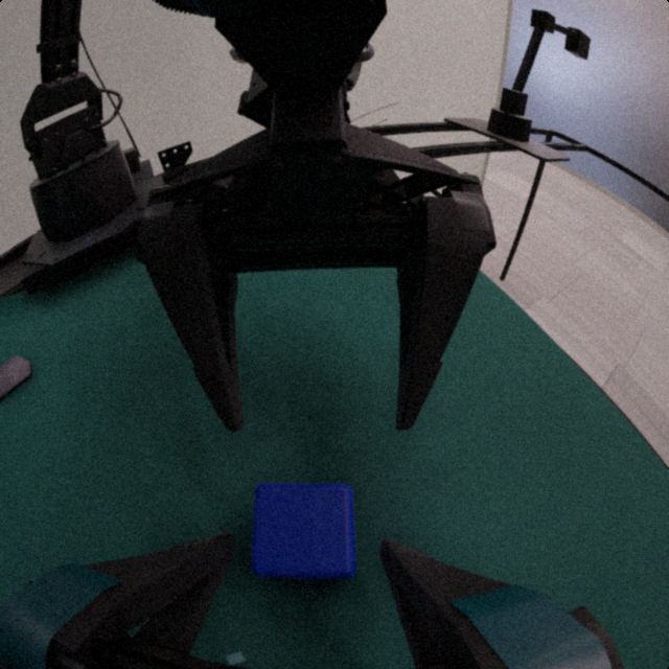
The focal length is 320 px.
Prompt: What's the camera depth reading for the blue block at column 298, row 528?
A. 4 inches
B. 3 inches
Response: A

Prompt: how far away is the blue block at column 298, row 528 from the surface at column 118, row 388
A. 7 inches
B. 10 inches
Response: A

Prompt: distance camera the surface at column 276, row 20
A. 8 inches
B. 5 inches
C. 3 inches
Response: C

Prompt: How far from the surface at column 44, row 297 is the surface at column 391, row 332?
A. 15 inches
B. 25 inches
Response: A

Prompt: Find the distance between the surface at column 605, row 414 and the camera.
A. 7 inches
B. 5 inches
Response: A

